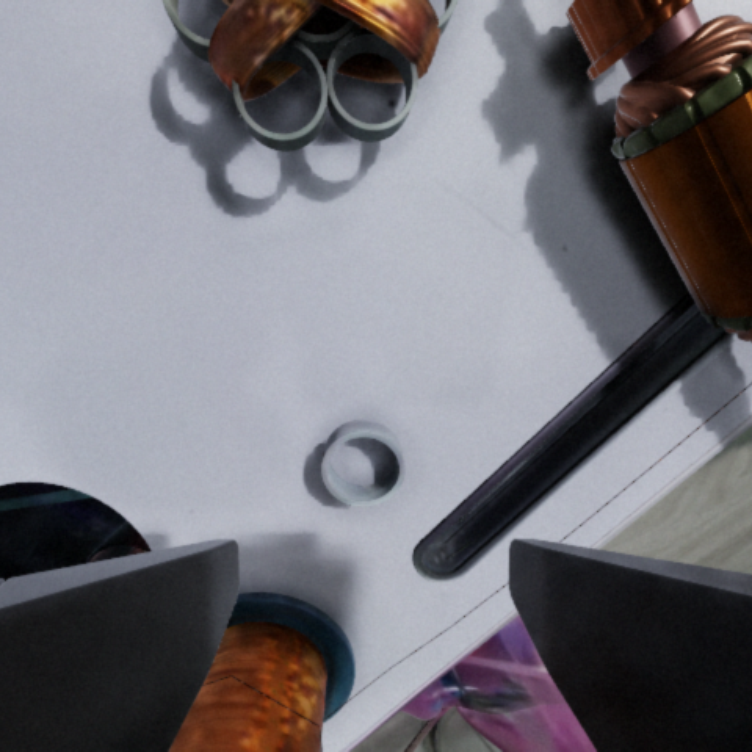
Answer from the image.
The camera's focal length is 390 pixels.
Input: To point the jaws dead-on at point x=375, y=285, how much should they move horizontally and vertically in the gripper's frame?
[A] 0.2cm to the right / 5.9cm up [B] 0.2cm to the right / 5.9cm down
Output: [A]
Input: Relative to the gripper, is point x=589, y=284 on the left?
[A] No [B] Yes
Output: [A]
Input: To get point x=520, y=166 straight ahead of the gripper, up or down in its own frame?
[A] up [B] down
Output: [A]
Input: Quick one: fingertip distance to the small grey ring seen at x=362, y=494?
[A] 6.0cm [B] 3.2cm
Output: [A]
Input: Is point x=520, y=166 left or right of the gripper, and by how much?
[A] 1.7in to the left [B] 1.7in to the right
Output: [B]
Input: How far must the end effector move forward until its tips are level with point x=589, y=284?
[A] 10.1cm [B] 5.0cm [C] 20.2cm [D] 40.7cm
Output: [B]
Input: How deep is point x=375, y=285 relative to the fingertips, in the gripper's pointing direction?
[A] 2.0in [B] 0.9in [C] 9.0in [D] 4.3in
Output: [A]
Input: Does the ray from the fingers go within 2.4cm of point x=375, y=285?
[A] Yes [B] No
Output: [B]
